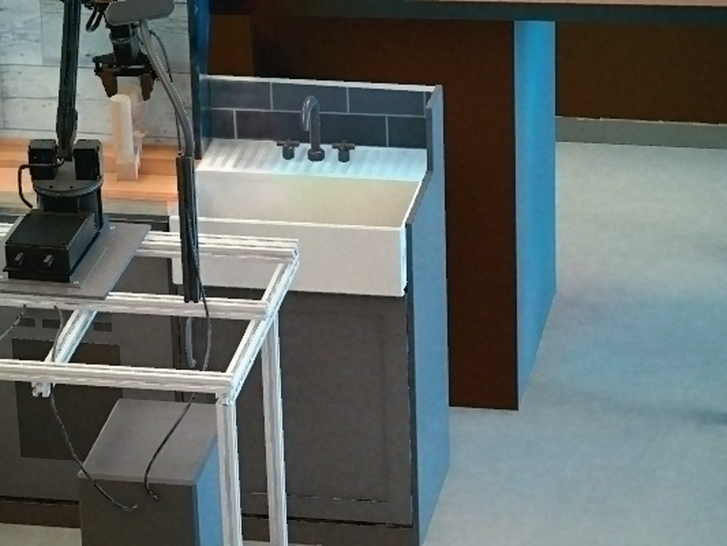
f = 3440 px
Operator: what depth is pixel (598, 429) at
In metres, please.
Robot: 5.45 m
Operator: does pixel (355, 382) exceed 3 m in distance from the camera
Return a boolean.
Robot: true
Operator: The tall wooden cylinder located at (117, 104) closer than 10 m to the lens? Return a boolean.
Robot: true
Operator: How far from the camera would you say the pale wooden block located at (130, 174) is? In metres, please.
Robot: 5.04 m
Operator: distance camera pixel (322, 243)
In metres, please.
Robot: 4.90 m
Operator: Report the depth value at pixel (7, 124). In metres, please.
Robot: 5.19 m
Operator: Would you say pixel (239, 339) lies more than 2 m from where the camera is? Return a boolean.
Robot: true
